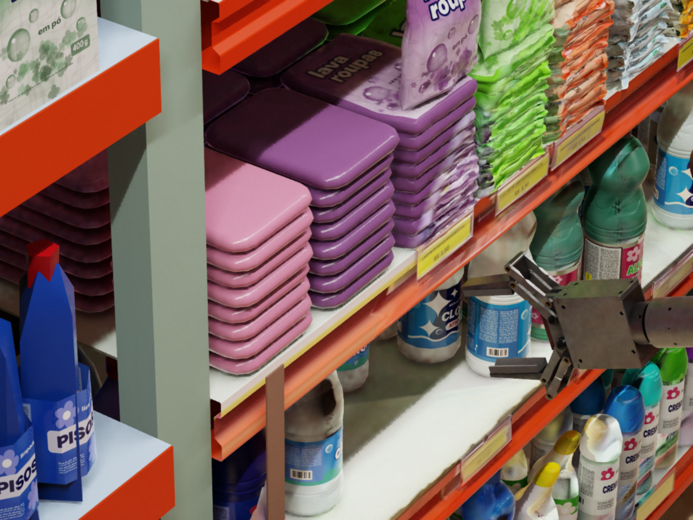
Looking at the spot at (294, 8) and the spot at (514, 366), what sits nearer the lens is the spot at (294, 8).
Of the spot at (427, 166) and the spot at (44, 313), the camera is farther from the spot at (427, 166).
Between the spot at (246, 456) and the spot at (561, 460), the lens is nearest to the spot at (246, 456).
